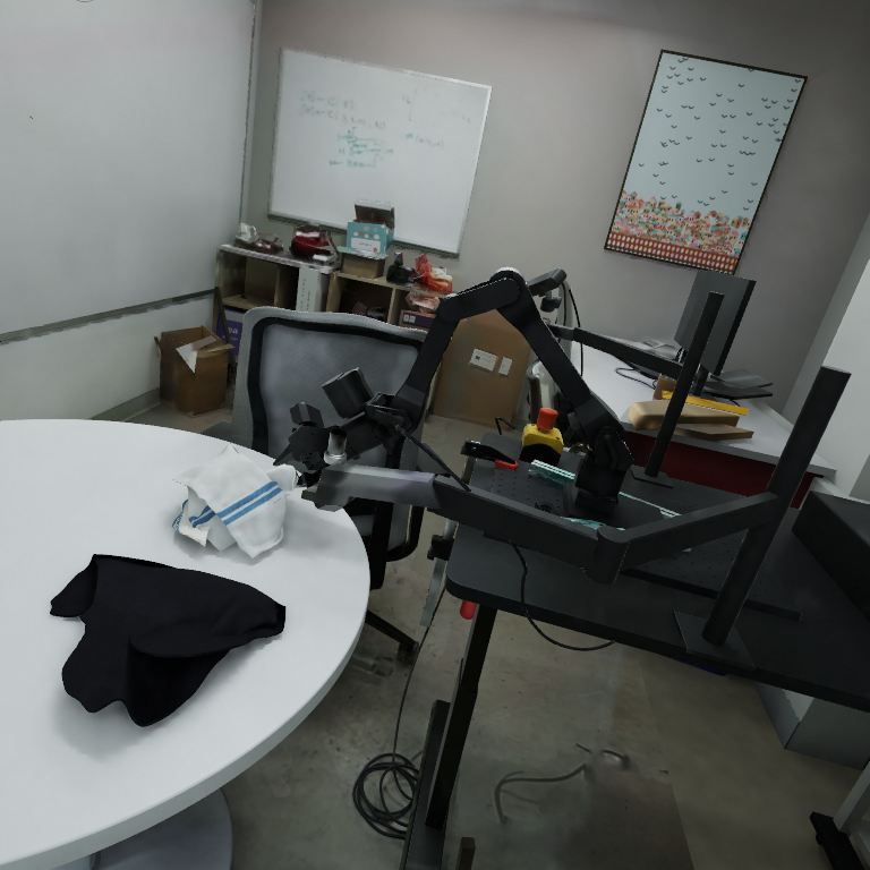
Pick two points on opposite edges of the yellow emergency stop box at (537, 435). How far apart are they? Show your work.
Actual size ≈ 7.8 cm
Edges: (522, 433), (561, 438)
Size in the image = √((561 − 522)² + (438 − 433)²) = 39 px
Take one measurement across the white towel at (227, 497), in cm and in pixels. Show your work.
Actual size ≈ 15.3 cm
Edges: (187, 487), (285, 513)
Size in the image = √((285 − 187)² + (513 − 487)²) = 101 px
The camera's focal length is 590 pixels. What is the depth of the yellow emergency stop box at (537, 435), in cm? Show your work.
Depth = focal length × actual size ÷ size in the image = 590 × 7.8 ÷ 39 = 118.0 cm
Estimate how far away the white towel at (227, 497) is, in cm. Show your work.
Depth = focal length × actual size ÷ size in the image = 590 × 15.3 ÷ 101 = 89.4 cm
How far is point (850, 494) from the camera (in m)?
1.78
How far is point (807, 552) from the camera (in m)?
1.04
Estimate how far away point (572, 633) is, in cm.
200.4
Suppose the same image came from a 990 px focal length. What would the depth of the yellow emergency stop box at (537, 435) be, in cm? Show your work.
Depth = focal length × actual size ÷ size in the image = 990 × 7.8 ÷ 39 = 198.0 cm
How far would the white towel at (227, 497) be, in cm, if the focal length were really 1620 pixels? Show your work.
Depth = focal length × actual size ÷ size in the image = 1620 × 15.3 ÷ 101 = 245.4 cm
